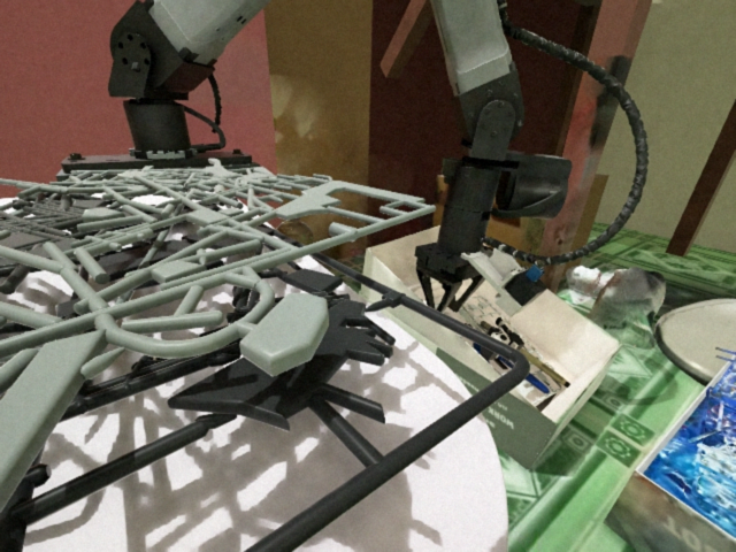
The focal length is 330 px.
How far into the scene is the white plastic bag located at (579,282), counting from the camera?
[1] 444 mm
[2] 1934 mm
[3] 1184 mm
[4] 725 mm
Answer:
4
Need the farther of point (713,477) and the grey runner located at (35,413) from the camera.
[1] the grey runner located at (35,413)
[2] point (713,477)
Answer:
2
Range to the black runner located at (227,384)?
[1] 8 mm
[2] 31 mm
[3] 16 mm
[4] 59 mm
Answer:
4
Of point (508,350) and point (707,208), which one is farther from the camera?
[1] point (707,208)
[2] point (508,350)
Answer:
1
Check: point (573,362) nearer than 1000 mm to camera?
[1] Yes
[2] No
Answer:
1
Which is farther away in this picture, point (193,368) or point (312,213)?
[1] point (312,213)
[2] point (193,368)
Answer:
1
